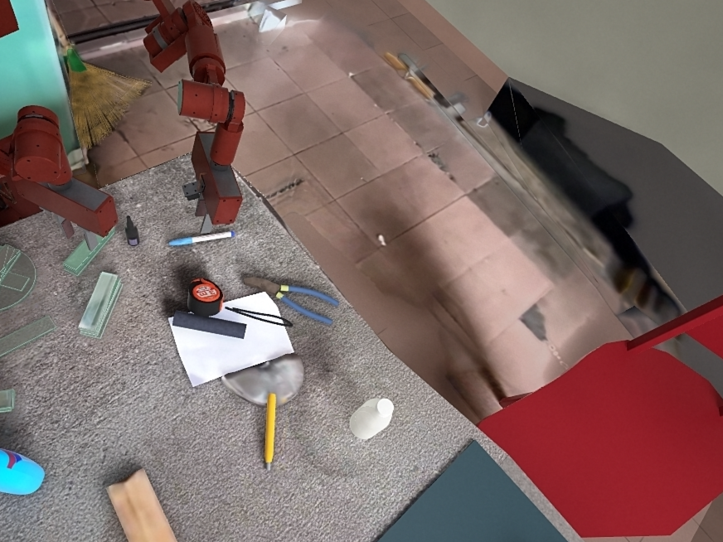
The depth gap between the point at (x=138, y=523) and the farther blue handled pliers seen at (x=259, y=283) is 28.3 cm.
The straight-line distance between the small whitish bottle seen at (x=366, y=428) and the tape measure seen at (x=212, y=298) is 38.4 cm.
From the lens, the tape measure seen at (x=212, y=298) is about 94.9 cm away.
